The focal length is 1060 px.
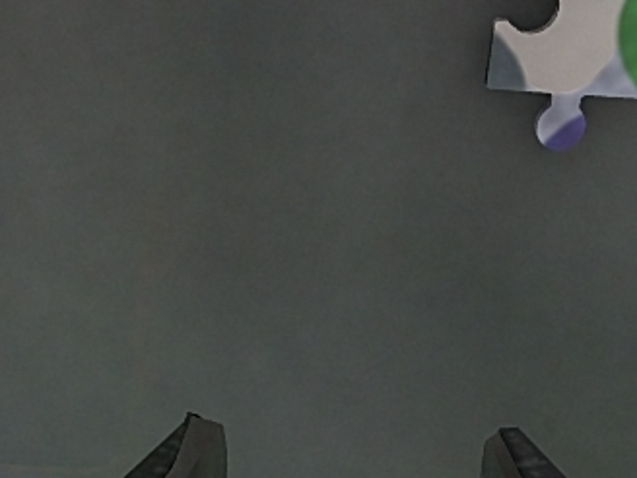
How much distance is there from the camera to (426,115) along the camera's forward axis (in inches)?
7.72

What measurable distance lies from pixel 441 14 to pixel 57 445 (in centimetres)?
12.0

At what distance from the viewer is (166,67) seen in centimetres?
19.1

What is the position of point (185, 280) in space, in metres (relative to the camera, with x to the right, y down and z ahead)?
(-0.026, 0.008, 0.210)

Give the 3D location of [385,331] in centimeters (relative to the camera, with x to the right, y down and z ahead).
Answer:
(1.4, 1.9, 21.6)

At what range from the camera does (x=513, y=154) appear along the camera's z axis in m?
0.20

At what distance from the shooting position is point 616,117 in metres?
0.20

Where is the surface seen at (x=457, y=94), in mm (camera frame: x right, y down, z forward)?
(25, -26, 195)

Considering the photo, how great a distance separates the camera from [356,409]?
0.22m

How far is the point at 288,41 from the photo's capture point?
0.19 metres

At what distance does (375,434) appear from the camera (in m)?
0.23

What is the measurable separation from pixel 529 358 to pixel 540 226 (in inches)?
1.19

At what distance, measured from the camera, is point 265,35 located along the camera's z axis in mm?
189

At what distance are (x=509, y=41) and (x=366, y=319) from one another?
0.06 metres

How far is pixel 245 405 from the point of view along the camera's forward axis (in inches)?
8.77
